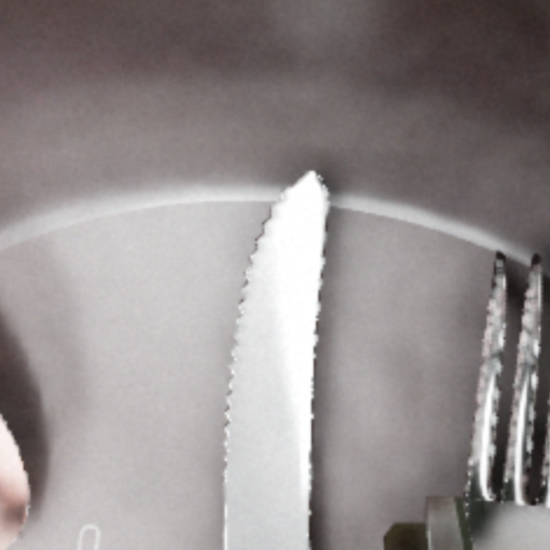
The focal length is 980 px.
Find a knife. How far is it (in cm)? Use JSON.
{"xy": [286, 403], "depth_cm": 17.6}
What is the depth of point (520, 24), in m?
0.128
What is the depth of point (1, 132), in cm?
15.7
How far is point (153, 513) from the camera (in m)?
0.188
